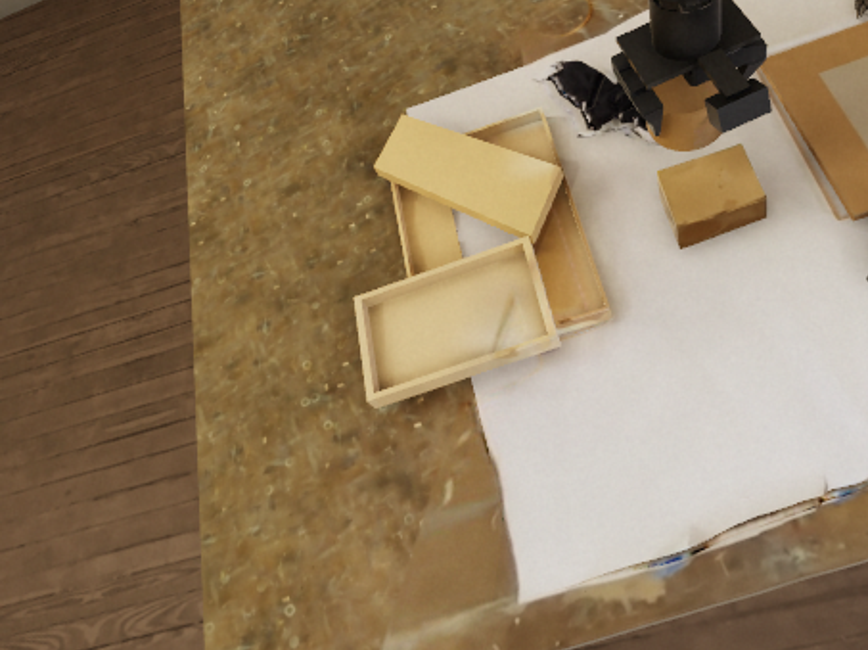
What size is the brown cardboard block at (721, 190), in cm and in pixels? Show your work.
Physical size ≈ 9.5 cm
Endpoints: (665, 212), (756, 177)
Size in pixels = √((756 − 665)² + (212 − 177)²) = 97 px
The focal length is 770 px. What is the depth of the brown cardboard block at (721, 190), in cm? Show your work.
Distance from the camera = focal length × physical size ÷ size in pixels = 770 × 9.5 ÷ 97 = 75.4 cm
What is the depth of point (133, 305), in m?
2.01
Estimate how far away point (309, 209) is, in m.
0.97
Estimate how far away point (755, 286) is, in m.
0.76
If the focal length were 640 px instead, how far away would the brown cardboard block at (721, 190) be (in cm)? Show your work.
Distance from the camera = focal length × physical size ÷ size in pixels = 640 × 9.5 ÷ 97 = 62.7 cm
